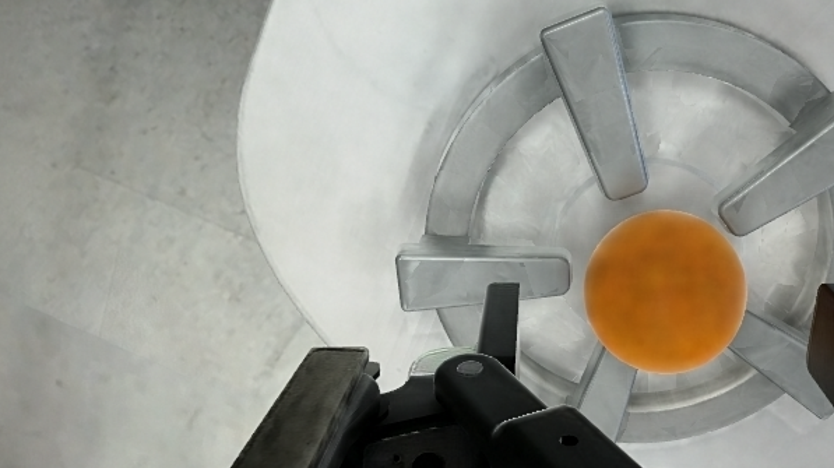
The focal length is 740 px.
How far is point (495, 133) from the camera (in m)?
0.201
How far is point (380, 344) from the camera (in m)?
0.241
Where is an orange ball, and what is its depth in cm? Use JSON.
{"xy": [648, 315], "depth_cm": 17.5}
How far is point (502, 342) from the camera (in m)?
0.133
